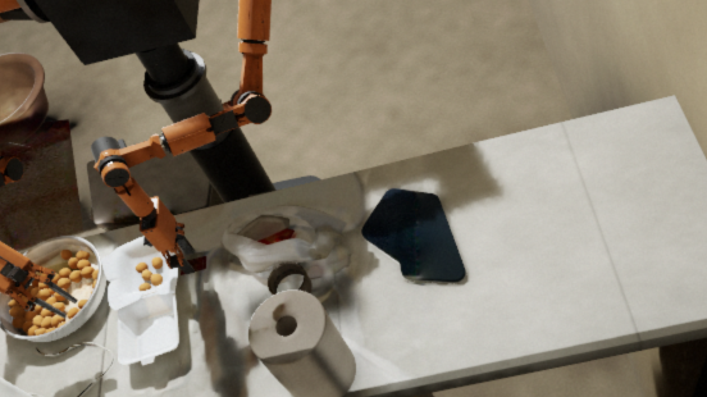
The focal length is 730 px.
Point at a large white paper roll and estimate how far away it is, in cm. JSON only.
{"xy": [304, 336], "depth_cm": 127.9}
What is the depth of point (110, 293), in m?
1.63
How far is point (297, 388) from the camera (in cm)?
135.3
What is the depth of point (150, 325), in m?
1.63
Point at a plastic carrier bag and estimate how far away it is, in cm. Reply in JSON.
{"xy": [264, 223], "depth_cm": 168.2}
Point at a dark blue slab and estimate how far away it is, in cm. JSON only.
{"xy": [393, 219], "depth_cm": 162.4}
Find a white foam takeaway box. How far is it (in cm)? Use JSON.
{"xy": [160, 331], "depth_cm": 161.6}
